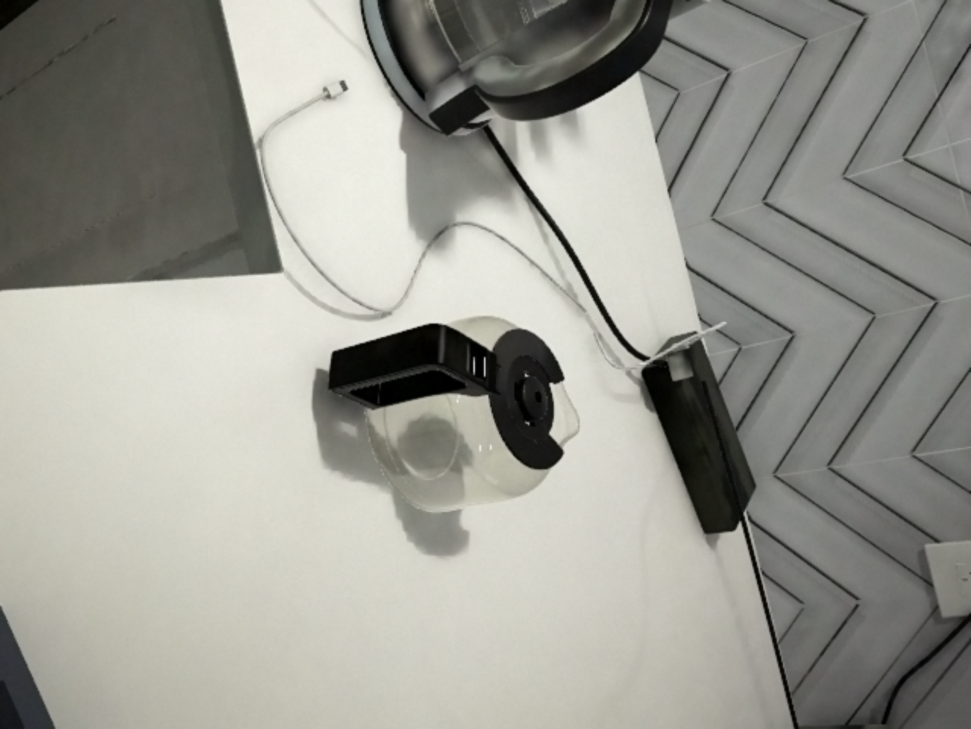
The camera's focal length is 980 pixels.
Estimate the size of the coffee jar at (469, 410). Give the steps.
Actual size ≈ 13.8 cm
Endpoints: (370, 440), (562, 384)
Size in pixels = √((562 − 370)² + (440 − 384)²) = 200 px
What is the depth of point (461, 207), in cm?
79.0
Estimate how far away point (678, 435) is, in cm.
98.6
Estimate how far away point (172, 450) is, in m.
0.521
